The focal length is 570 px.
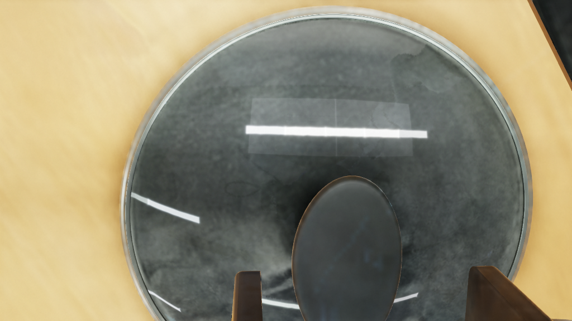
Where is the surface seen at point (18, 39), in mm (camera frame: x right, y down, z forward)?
(-105, -47, 223)

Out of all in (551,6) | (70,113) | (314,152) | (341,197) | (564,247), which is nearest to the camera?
(341,197)

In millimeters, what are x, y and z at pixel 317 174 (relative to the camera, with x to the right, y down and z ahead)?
(11, 5, 210)

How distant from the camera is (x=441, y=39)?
0.713ft

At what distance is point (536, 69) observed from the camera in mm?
236

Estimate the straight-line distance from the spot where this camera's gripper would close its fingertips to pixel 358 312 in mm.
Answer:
29

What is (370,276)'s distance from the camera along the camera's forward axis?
0.613 ft

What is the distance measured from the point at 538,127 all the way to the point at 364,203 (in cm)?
10.5

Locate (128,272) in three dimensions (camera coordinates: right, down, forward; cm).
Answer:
(-6.8, 4.9, 24.6)

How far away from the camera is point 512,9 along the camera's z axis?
0.230m

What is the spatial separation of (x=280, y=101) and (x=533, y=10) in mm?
111

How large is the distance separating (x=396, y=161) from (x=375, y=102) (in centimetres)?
2.3

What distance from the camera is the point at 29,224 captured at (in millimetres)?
239

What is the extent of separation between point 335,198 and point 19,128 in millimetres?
135

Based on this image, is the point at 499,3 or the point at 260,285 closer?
the point at 260,285

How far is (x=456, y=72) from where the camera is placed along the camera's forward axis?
219mm

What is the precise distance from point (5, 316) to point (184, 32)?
0.478 feet

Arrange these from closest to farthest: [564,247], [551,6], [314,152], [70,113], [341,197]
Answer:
1. [341,197]
2. [314,152]
3. [70,113]
4. [564,247]
5. [551,6]

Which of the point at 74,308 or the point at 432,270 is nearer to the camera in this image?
the point at 432,270

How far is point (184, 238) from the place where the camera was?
22.1 cm

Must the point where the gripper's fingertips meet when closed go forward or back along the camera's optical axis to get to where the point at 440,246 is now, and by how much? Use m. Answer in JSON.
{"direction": "forward", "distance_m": 0.058}

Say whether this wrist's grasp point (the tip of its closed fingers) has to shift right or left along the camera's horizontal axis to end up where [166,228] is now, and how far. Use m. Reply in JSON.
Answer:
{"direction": "left", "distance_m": 0.069}

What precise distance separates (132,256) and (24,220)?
0.050m

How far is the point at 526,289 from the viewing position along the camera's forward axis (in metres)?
0.258

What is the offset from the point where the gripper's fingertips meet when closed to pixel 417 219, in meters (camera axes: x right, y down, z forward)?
(0.028, -0.015, 0.053)

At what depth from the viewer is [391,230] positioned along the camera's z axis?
18.4cm

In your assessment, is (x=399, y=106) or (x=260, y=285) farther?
(x=399, y=106)
